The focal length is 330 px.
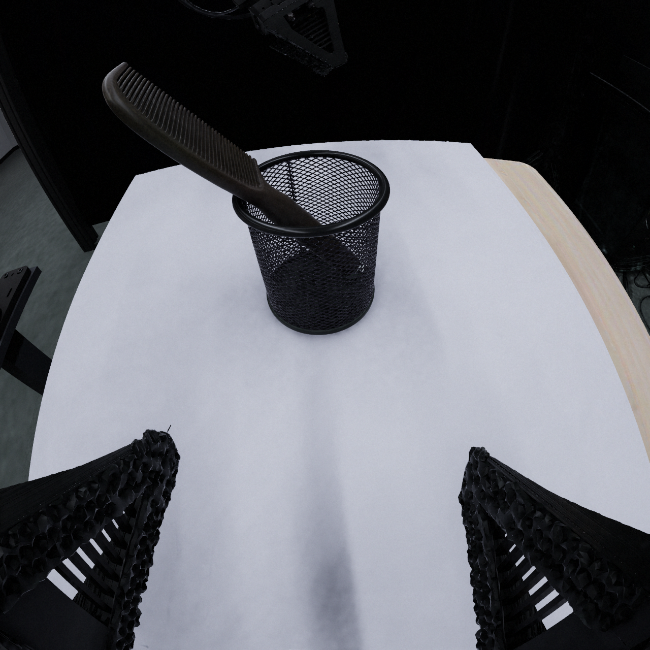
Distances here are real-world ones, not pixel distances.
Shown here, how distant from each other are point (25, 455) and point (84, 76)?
4.465 ft

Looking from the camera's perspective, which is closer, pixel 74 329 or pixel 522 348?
pixel 522 348

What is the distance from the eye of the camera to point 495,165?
1.339 ft

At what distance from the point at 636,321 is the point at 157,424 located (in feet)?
1.547

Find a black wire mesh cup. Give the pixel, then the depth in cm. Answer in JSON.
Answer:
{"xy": [311, 301], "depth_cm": 24.8}

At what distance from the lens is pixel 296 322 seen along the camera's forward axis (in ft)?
0.747

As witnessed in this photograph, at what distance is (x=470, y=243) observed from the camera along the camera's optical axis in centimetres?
28.2

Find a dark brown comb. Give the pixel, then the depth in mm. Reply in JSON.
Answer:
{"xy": [166, 128], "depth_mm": 115}

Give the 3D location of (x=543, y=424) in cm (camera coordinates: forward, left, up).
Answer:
(18.5, -15.1, -6.9)

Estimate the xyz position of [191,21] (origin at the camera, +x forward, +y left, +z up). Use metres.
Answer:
(0.653, 0.423, 0.960)

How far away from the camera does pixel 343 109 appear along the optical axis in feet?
3.273

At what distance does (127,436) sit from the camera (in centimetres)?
19.4

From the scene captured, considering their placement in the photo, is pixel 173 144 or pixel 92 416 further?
pixel 92 416

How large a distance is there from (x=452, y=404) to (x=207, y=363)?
0.172 meters

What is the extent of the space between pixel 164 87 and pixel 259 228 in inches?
45.84

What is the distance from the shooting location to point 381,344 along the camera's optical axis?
0.746 ft

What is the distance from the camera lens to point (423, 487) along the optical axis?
0.172 meters

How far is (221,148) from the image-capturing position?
152 mm

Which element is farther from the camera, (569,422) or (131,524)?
(569,422)
